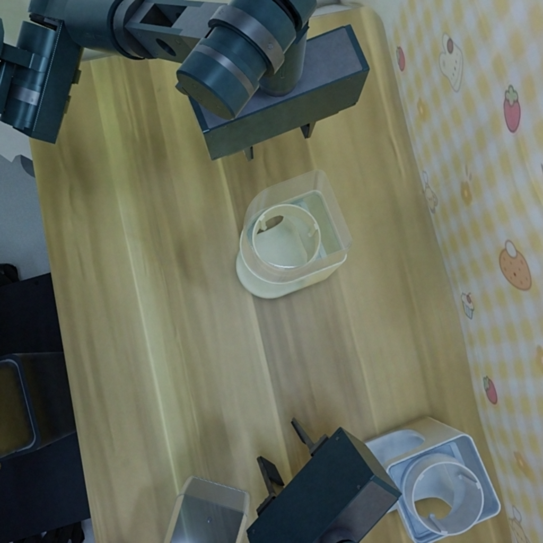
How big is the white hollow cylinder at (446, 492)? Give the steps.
Actual size ≈ 8.6 cm
Edges: (419, 520), (469, 469)
Size in the image = √((469 - 419)² + (520 - 469)²) = 71 px
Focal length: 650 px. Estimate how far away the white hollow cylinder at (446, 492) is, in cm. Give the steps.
Distance = focal length × actual size / size in the image = 650 × 8.6 / 71 = 78.7 cm
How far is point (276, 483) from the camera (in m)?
0.730
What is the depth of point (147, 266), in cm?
100.8
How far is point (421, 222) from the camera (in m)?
1.020
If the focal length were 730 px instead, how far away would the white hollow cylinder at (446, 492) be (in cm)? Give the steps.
Distance = focal length × actual size / size in the image = 730 × 8.6 / 71 = 88.4 cm
